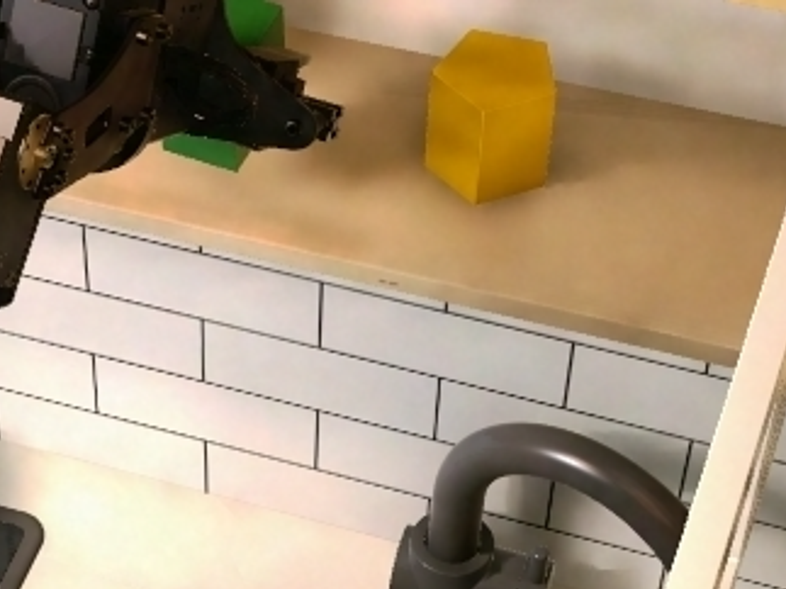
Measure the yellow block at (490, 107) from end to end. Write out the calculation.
True size ≈ 5.4 cm
Opposite edges: (479, 203), (499, 34)
Size in the image = sqrt((499 - 479)^2 + (203 - 34)^2) = 170 px
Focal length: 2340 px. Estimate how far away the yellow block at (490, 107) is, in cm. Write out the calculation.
Distance = focal length * true size / size in the image = 2340 * 5.4 / 170 = 74.3 cm
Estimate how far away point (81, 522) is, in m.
1.013
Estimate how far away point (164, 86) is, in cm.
64.9
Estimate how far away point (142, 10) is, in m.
0.611
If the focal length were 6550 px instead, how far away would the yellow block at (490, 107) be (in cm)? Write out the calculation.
Distance = focal length * true size / size in the image = 6550 * 5.4 / 170 = 208.1 cm
